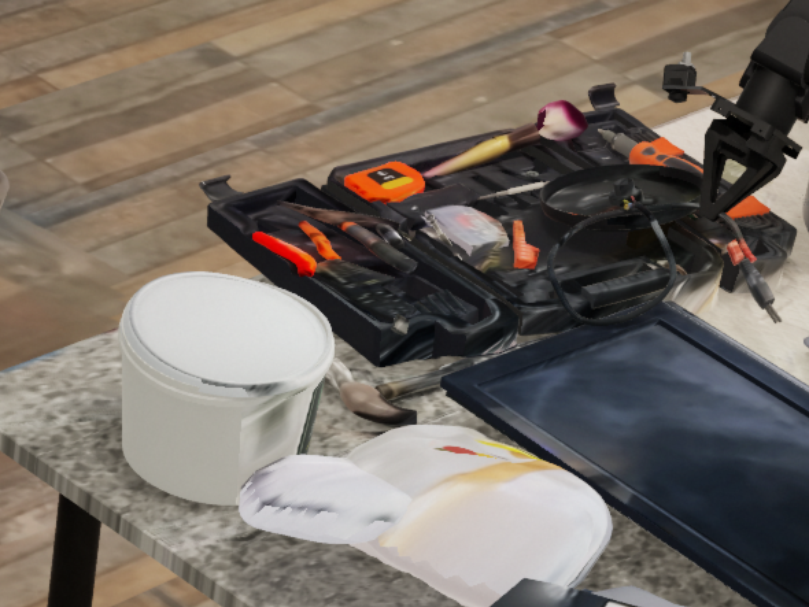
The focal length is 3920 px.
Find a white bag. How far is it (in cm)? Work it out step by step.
Position in the image: (454, 488)
Edges: (302, 454), (593, 565)
Span in pixels = sqrt((593 - 302)**2 + (565 - 454)**2) = 311 px
Actual span ~ 25.9 cm
Distance from the camera = focal length * actual span / span in pixels = 3920 * 25.9 / 311 = 326.5 cm
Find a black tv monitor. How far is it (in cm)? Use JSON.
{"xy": [745, 506], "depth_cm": 331.3}
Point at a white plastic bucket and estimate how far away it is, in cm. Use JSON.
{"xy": [231, 440], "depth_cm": 325.7}
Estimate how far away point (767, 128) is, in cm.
356.8
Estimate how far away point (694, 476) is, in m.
3.34
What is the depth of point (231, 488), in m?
3.29
